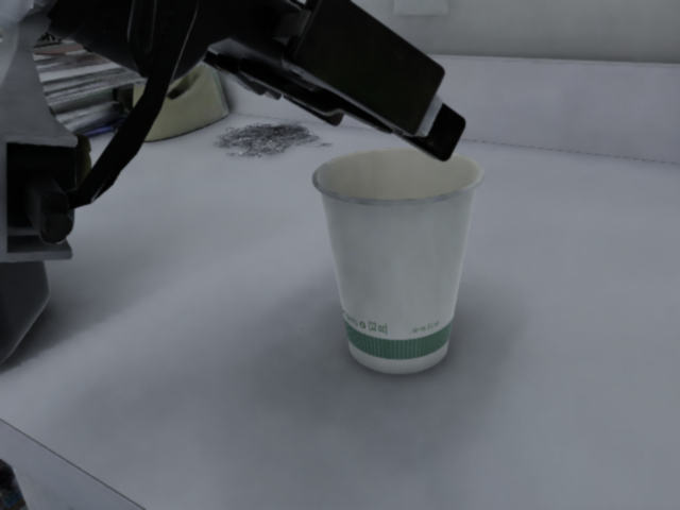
<question>For a 100 millimeters opening, is the white paper cup at 392,239 narrow enough?</question>
<answer>Yes.</answer>
<question>Tell me the actual length of the white paper cup at 392,239.</question>
<answer>I'd put the white paper cup at 392,239 at 126 millimeters.</answer>
<question>Give me the depth of the white paper cup at 392,239.</question>
<answer>Close to 282 millimeters.</answer>
